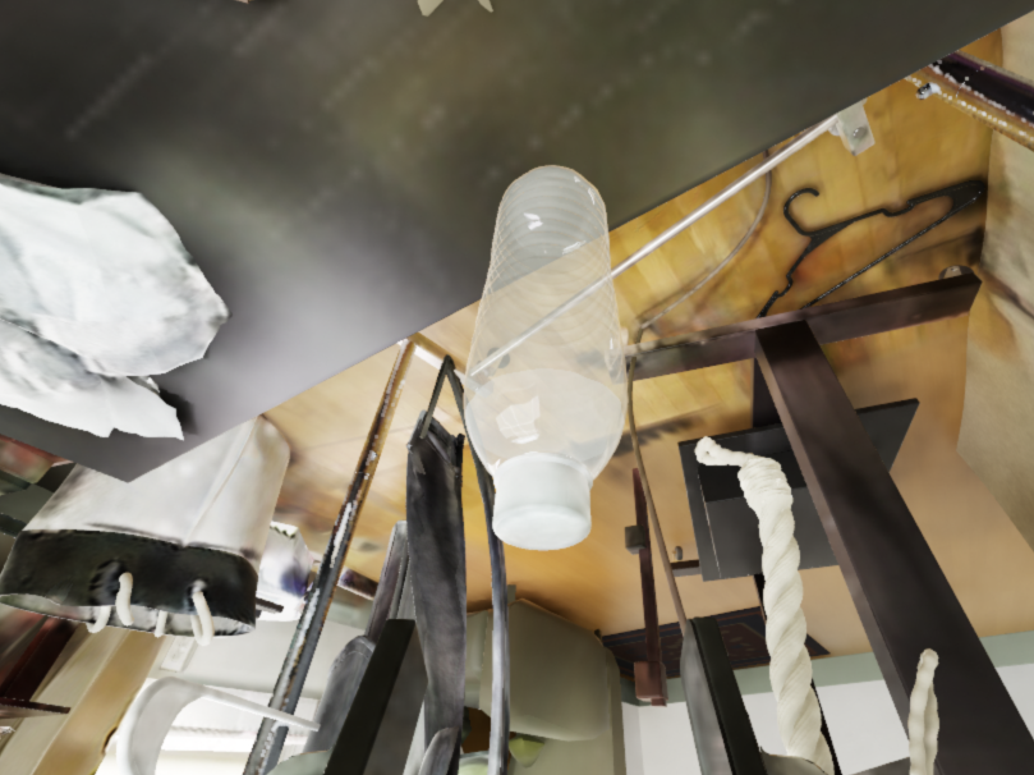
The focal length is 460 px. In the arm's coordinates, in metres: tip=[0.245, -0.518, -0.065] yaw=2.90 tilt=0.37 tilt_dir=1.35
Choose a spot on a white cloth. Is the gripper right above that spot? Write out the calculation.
White cloth: pixel (69, 289)
Going straight down, the gripper lands at: (555, 518)
Offset right in the image ≈ -0.298 m
Offset up in the image ≈ -0.044 m, ignoring height (the point only appears above the landing spot because of the viewpoint)
Image right, in the arm's axes = (cos(yaw), sin(yaw)) = (cos(2.90), sin(2.90)) = (-0.971, 0.239)
Image up, in the arm's axes = (-sin(yaw), cos(yaw)) = (-0.239, -0.971)
Move = offset right * image right + offset up * image up = -0.298 * (-0.971, 0.239) + (-0.044) * (-0.239, -0.971) = (0.300, -0.028) m
Goal = tip + move = (0.245, -0.518) + (0.300, -0.028) = (0.545, -0.546) m
Length of the move = sqrt(0.300^2 + (-0.028)^2) = 0.301 m
Lined up (within 0.02 m)? 0.301 >= 0.02, so no
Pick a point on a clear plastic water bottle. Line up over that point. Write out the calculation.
Clear plastic water bottle: pixel (550, 261)
Going straight down, the gripper lands at: (555, 518)
Offset right in the image ≈ -0.003 m
Offset up in the image ≈ 0.022 m
Image right, in the arm's axes = (cos(yaw), sin(yaw)) = (cos(2.90), sin(2.90)) = (-0.971, 0.239)
Image up, in the arm's axes = (-sin(yaw), cos(yaw)) = (-0.239, -0.971)
Move = offset right * image right + offset up * image up = -0.003 * (-0.971, 0.239) + 0.022 * (-0.239, -0.971) = (-0.002, -0.022) m
Goal = tip + move = (0.245, -0.518) + (-0.002, -0.022) = (0.243, -0.540) m
Length of the move = sqrt((-0.002)^2 + (-0.022)^2) = 0.022 m
Lined up before moving (within 0.02 m)? 0.022 >= 0.02, so no
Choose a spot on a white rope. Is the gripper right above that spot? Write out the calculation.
White rope: pixel (789, 696)
Going straight down, the gripper lands at: (555, 518)
Offset right in the image ≈ 0.069 m
Offset up in the image ≈ -0.042 m
Image right, in the arm's axes = (cos(yaw), sin(yaw)) = (cos(2.90), sin(2.90)) = (-0.971, 0.239)
Image up, in the arm's axes = (-sin(yaw), cos(yaw)) = (-0.239, -0.971)
Move = offset right * image right + offset up * image up = 0.069 * (-0.971, 0.239) + (-0.042) * (-0.239, -0.971) = (-0.057, 0.057) m
Goal = tip + move = (0.245, -0.518) + (-0.057, 0.057) = (0.188, -0.461) m
Length of the move = sqrt((-0.057)^2 + 0.057^2) = 0.081 m
Lined up (within 0.02 m)? 0.081 >= 0.02, so no
